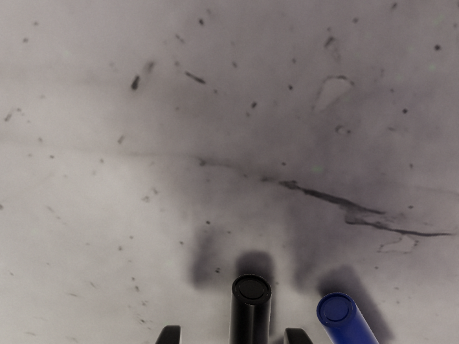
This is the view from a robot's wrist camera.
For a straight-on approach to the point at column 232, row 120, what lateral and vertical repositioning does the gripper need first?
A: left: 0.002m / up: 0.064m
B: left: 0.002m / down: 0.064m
A
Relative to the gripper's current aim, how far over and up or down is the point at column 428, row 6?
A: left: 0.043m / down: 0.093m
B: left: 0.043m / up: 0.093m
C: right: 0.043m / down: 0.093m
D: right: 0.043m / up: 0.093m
D
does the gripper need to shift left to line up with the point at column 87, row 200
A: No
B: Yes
B
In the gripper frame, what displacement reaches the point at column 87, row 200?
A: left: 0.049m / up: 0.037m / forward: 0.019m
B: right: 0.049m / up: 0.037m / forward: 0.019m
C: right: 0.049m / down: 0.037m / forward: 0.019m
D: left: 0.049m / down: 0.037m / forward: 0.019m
A
